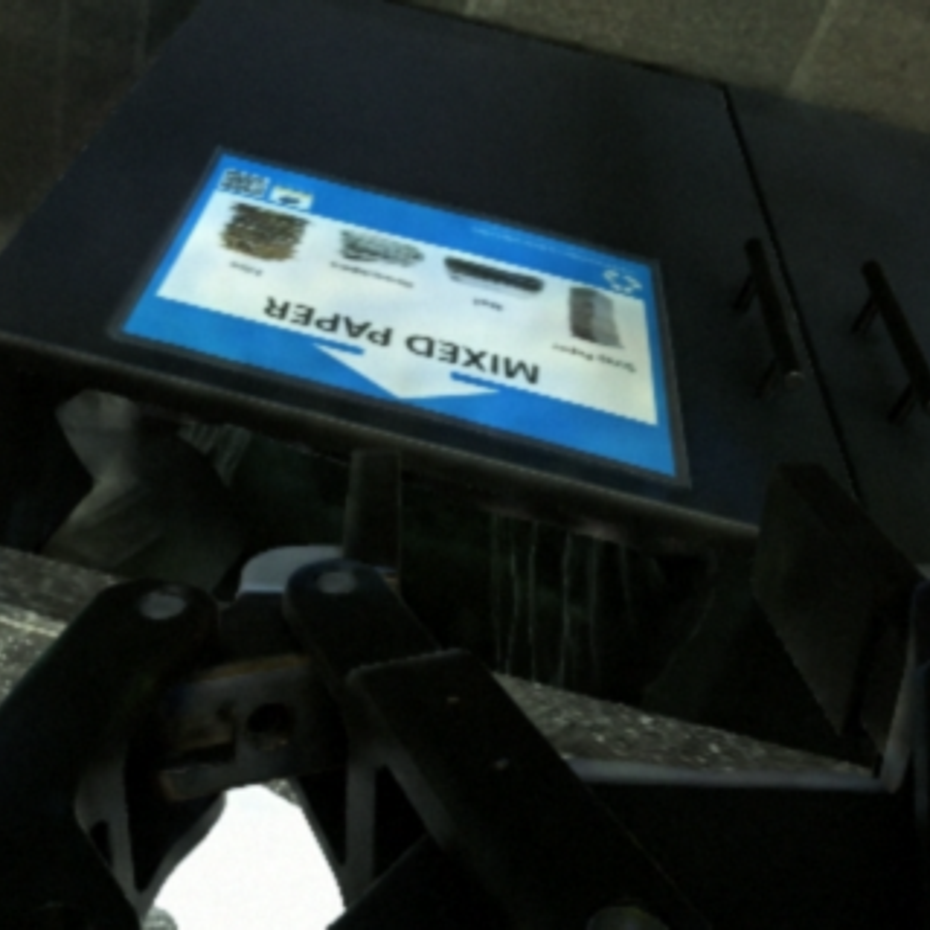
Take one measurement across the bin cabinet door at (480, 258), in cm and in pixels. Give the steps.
True size ≈ 43.0 cm
Endpoints: (79, 154), (801, 341)
Apparent size = sqrt((801 - 79)^2 + (341 - 154)^2) = 746 px
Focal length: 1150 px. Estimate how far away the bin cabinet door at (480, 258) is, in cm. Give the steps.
Depth = focal length * true size / apparent size = 1150 * 43.0 / 746 = 66.3 cm
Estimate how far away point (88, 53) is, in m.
1.166
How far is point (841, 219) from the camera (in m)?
0.862
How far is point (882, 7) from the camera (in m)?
1.025
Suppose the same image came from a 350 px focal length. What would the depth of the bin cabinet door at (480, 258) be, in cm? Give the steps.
Depth = focal length * true size / apparent size = 350 * 43.0 / 746 = 20.2 cm
